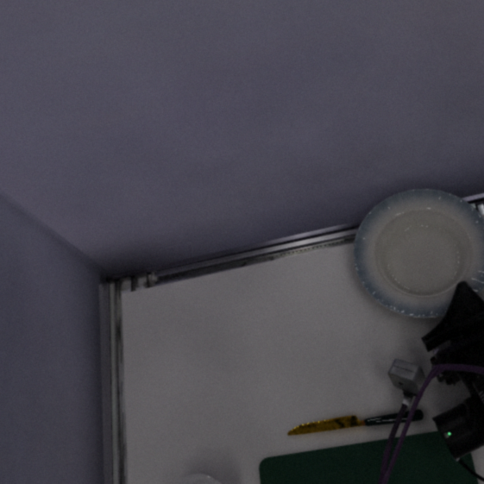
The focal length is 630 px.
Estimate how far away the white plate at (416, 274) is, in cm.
95.9
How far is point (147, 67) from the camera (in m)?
0.698
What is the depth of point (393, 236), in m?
1.010
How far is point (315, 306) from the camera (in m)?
1.001
